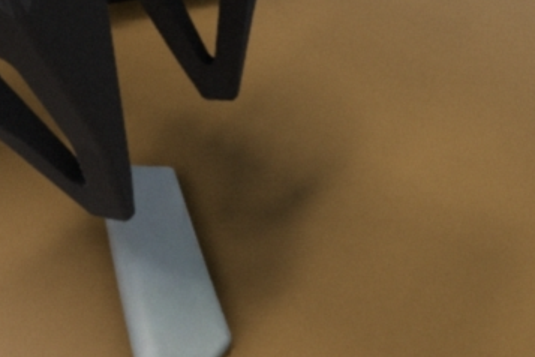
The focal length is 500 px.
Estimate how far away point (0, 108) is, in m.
0.122
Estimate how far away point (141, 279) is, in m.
0.167
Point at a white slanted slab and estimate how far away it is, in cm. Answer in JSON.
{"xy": [156, 303], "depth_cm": 16.3}
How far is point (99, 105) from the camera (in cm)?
10.4
